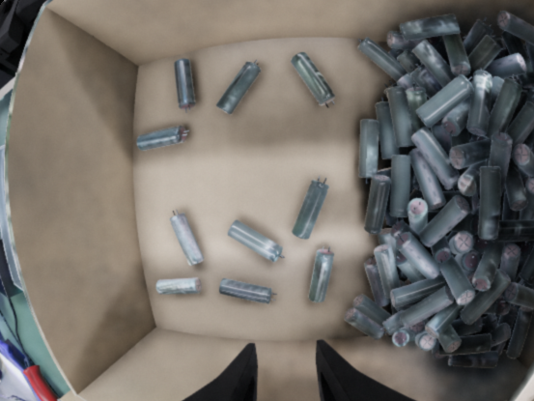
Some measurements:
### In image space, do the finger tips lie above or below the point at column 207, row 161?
In the photo, the finger tips are below the point at column 207, row 161.

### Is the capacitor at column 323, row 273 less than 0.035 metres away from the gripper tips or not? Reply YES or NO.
NO

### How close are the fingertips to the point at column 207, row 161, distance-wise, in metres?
approx 0.139 metres

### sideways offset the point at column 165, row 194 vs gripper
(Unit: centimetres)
Roughly 9.5 centimetres to the left.

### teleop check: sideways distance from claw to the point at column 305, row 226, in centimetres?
It's 1.5 centimetres to the right.

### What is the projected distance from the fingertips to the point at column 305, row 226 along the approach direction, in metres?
The point at column 305, row 226 is 0.075 metres ahead.

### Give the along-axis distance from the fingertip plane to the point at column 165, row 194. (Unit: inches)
That'd be 3.8 inches.

